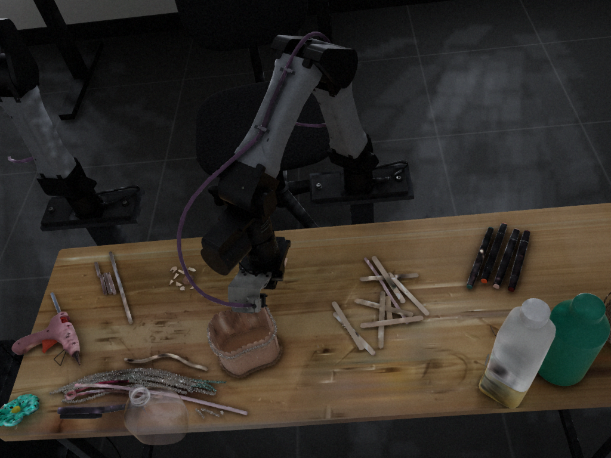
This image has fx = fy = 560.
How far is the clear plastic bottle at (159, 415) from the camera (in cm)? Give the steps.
True span ≈ 10.9 cm
Opposite edges: (124, 411), (189, 420)
Span in the image = √((189 - 124)² + (420 - 411)²) = 66 px
Distance = focal length × true span / span in the image = 560 × 10.9 / 66 = 92.5 cm
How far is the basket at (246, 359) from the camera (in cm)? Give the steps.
True span ≈ 11.2 cm
Opposite edges: (213, 351), (276, 326)
Span in the image = √((276 - 213)² + (351 - 326)²) = 68 px
Distance = focal length × true span / span in the image = 560 × 11.2 / 68 = 92.2 cm
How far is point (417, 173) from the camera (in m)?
2.27
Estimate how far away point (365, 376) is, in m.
0.96
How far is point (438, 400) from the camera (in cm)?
91.7
